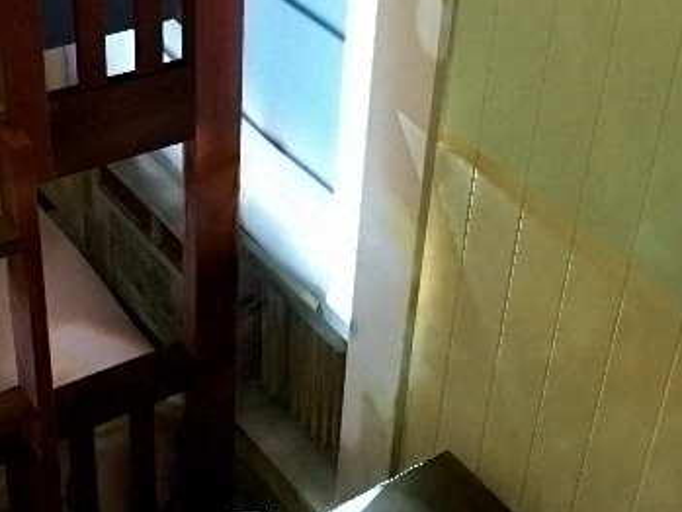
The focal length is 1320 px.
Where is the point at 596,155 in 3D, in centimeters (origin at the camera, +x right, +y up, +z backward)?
(27.0, 10.6, -137.2)

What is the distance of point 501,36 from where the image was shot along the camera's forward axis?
1436 millimetres

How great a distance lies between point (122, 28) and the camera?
1.75 m

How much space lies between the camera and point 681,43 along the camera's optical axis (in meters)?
1.23

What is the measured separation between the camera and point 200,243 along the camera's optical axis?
1.95 metres

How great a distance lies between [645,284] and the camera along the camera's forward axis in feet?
4.51

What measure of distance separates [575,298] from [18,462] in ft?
3.07

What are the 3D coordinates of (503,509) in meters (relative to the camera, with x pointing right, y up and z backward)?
(0.208, -0.323, -1.686)

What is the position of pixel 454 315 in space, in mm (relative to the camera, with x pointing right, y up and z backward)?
(147, -77, -1696)

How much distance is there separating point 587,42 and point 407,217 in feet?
1.39

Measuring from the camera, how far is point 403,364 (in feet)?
5.94

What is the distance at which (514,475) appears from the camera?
170.0 centimetres

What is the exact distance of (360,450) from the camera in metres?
1.99

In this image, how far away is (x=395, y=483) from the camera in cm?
171.1
